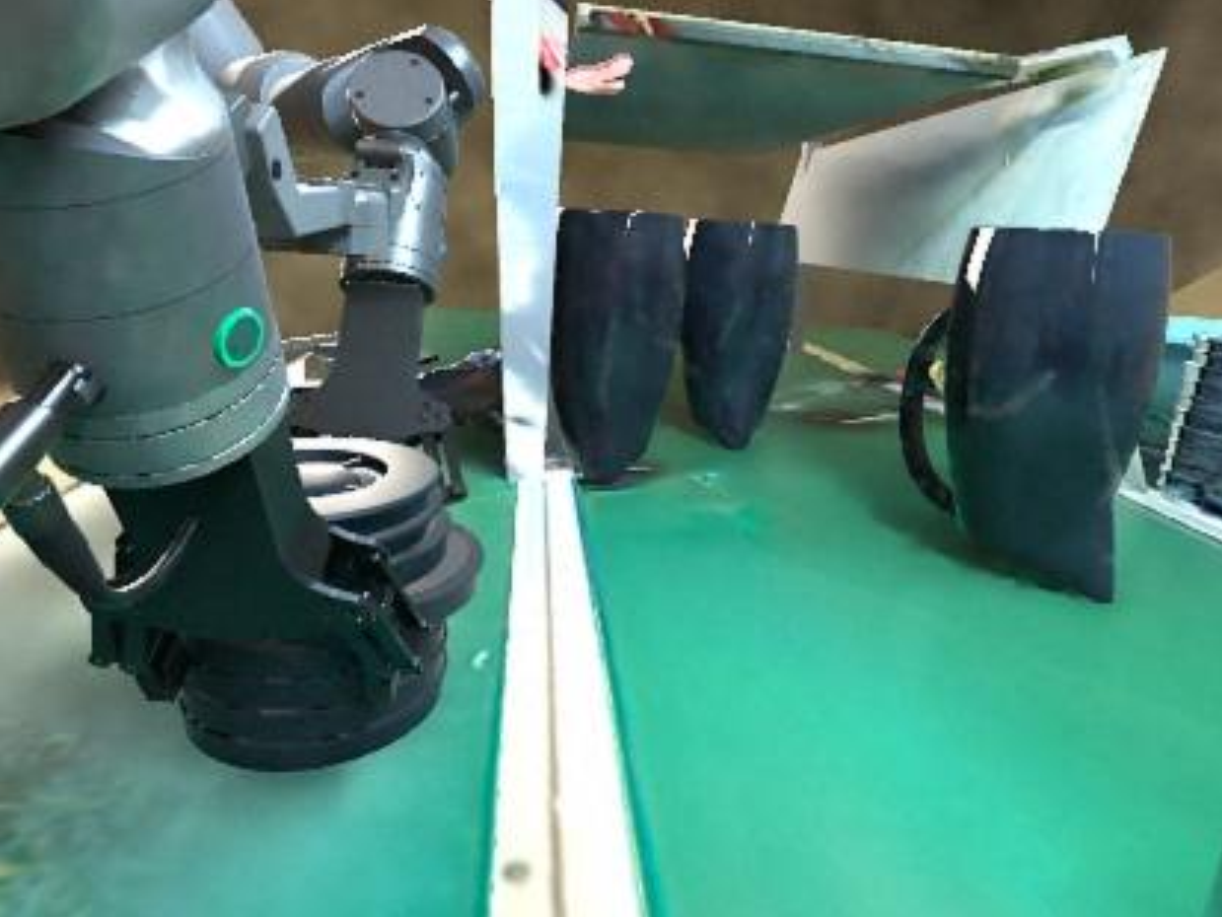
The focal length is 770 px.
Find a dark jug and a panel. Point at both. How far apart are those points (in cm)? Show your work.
Dark jug: pixel (1081, 418), depth ≈ 46.0 cm
Panel: pixel (880, 205), depth ≈ 106.5 cm
Difference in the image plane ≈ 26.3 cm
Depth difference = 106.5 − 46.0 = 60.5 cm
Total distance = √(difference in the image plane² + depth difference²) = √(26.3² + 60.5²) = 66.0 cm
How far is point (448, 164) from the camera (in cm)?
51.3
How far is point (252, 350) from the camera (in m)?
0.178
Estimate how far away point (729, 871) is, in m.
0.263
